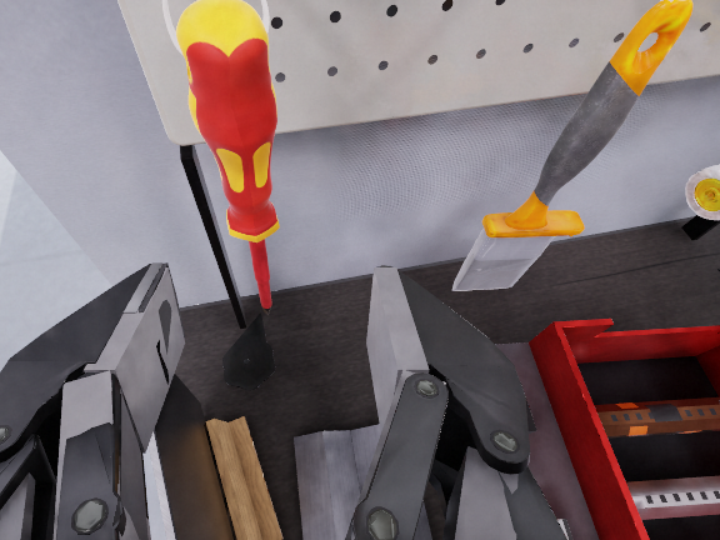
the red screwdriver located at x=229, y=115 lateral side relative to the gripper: left
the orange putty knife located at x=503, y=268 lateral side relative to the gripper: right
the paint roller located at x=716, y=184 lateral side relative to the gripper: right
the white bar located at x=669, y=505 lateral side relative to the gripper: right
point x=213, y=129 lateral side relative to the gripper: left
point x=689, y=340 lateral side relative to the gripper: right
